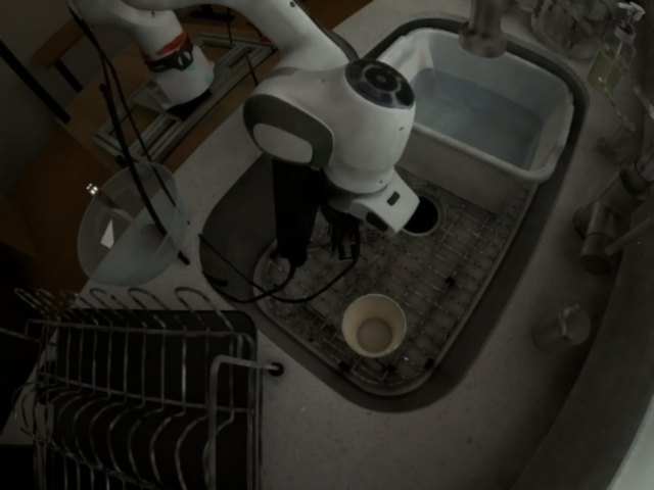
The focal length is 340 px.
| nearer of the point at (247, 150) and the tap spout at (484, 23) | The tap spout at (484, 23) |
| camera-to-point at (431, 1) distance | 59.8 cm |
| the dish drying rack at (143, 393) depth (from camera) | 27.5 cm |
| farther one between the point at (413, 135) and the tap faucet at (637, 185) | The point at (413, 135) |
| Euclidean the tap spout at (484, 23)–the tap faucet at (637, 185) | 22.5 cm |
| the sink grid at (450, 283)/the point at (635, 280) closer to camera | The point at (635, 280) |
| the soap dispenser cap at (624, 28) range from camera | 30.8 cm |
